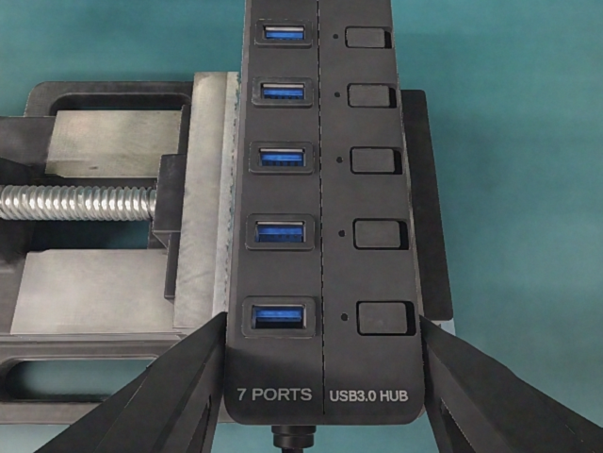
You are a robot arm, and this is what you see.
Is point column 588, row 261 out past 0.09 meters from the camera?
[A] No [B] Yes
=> B
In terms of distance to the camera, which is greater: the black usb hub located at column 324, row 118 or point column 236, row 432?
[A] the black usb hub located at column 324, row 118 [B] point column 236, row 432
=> B
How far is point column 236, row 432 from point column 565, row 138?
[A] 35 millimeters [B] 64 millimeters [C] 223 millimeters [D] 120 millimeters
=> C
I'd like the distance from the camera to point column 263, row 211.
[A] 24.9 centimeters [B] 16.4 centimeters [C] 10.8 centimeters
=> C
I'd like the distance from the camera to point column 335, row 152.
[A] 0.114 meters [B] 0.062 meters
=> A
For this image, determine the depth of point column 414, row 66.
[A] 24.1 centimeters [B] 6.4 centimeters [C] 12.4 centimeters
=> A
